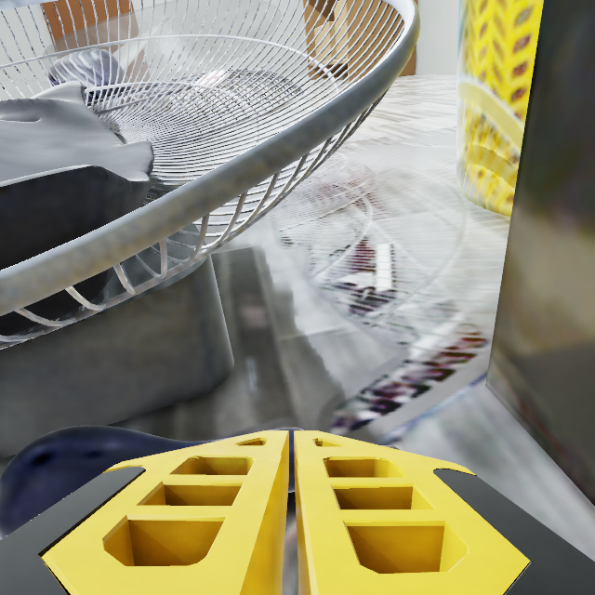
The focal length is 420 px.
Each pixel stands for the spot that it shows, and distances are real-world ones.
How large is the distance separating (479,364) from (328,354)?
66mm

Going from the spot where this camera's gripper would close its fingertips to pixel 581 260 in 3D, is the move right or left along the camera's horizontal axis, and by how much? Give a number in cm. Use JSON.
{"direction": "right", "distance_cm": 7.6}

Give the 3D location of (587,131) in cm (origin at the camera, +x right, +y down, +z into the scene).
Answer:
(7.0, -4.0, 10.1)

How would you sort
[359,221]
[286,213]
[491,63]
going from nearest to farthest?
[491,63], [359,221], [286,213]

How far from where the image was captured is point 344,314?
22.6 centimetres

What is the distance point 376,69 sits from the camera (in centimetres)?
13.6

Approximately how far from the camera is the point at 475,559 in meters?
0.04

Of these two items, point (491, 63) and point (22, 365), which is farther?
point (491, 63)

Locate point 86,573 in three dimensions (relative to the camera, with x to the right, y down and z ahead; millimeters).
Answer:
(-18, 23, 35)

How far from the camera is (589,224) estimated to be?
10.5 cm

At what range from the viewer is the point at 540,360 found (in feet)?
0.43

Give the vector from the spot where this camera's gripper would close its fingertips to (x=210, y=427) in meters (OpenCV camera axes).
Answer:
(-0.032, 0.017, 0.072)

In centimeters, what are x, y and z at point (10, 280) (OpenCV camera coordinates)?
(-5.8, -0.3, 8.4)

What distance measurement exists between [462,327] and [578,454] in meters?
0.09

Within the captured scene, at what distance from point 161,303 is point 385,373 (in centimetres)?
9.7

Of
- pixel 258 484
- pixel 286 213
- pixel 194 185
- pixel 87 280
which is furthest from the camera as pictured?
pixel 286 213

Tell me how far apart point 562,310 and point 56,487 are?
0.14 m

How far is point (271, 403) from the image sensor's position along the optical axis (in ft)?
0.56

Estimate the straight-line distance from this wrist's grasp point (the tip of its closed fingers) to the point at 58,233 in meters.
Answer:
0.09

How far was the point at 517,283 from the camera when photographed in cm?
13.7

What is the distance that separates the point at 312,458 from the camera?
0.222 ft

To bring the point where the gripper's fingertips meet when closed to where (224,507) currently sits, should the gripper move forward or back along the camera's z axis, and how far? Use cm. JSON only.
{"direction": "back", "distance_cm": 4.3}

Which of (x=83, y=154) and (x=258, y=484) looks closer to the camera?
(x=258, y=484)

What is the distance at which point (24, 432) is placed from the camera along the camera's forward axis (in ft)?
0.52

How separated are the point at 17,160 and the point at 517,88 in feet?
0.99

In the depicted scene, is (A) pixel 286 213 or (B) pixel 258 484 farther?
(A) pixel 286 213

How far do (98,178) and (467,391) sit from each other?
0.15 m
